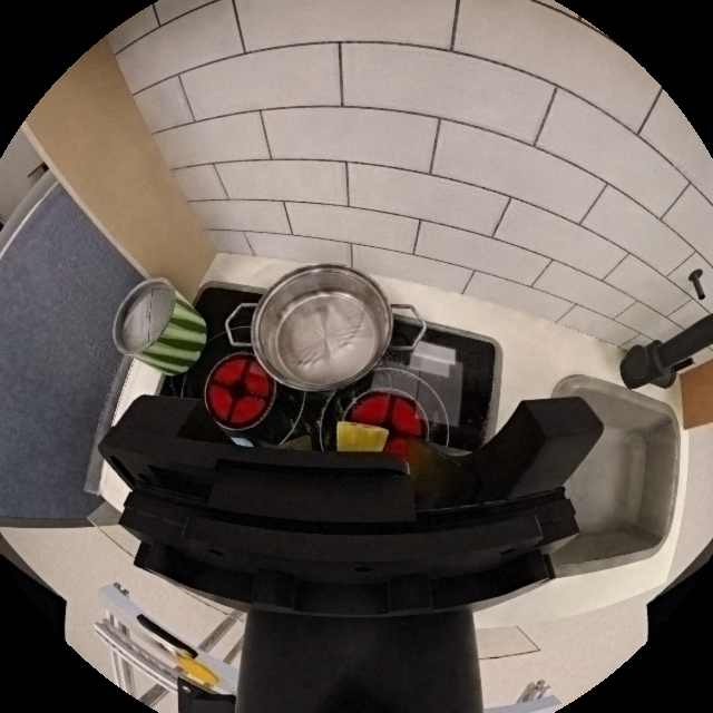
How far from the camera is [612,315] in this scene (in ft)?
0.58

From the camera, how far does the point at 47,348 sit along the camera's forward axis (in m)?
0.19

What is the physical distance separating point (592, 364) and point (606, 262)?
11.4 centimetres

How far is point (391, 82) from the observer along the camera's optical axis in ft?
0.28

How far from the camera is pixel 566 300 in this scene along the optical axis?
0.614 feet

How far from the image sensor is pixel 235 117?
11.3 cm

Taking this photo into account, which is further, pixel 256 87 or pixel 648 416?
pixel 648 416

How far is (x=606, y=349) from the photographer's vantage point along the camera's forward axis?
0.21m

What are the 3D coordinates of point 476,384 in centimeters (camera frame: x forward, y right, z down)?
(19.8, 9.0, 2.1)

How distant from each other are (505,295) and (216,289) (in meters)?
0.26

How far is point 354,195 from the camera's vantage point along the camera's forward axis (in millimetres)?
162

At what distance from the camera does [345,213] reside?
7.05 inches

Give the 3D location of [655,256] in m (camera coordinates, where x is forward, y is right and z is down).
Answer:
(0.105, 0.207, -0.069)

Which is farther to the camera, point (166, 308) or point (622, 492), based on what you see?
point (622, 492)

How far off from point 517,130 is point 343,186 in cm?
11.0

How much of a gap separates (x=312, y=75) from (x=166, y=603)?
4.612 ft

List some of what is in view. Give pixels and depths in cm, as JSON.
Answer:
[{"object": "green striped can", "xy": [148, 335], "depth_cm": 16.7}, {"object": "silver metal pot", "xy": [334, 301], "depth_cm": 22.4}]

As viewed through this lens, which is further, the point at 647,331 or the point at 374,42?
the point at 647,331
